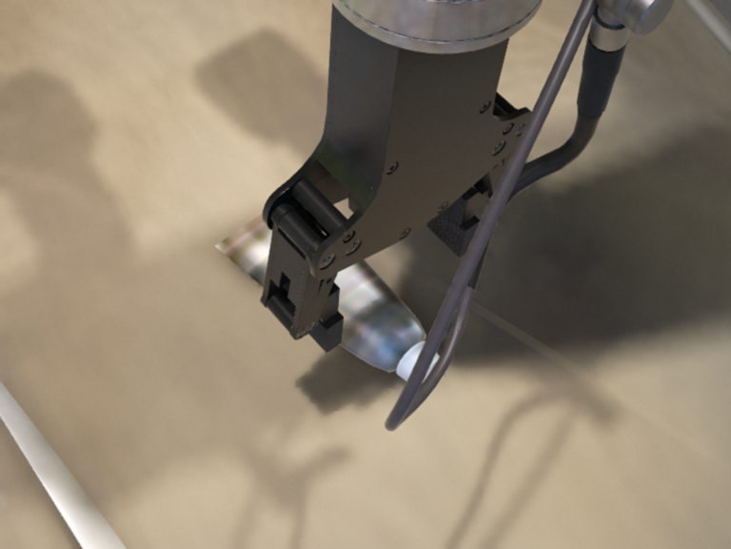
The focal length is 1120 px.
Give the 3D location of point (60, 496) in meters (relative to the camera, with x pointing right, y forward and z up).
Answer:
(-0.108, 0.395, -0.078)

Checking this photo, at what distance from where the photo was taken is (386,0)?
0.25m

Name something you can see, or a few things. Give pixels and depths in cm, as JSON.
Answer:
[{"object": "long thin strip", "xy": [65, 491], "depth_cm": 39.7}]

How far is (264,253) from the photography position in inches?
17.75

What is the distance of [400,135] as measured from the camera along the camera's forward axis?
0.984 feet

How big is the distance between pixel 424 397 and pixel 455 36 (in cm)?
8.9

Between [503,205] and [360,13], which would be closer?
[503,205]

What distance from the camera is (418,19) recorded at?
0.828 ft

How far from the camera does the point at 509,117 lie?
345 mm

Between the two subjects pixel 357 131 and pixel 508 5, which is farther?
pixel 357 131

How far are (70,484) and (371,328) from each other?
12.3 cm

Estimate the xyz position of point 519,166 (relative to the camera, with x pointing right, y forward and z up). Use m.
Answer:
(0.031, 0.227, 0.022)

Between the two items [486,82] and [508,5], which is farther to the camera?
[486,82]

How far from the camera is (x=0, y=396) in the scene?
41.6cm

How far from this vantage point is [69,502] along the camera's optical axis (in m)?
0.40

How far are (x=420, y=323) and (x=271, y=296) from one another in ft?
0.28

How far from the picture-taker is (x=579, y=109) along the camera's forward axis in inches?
10.38
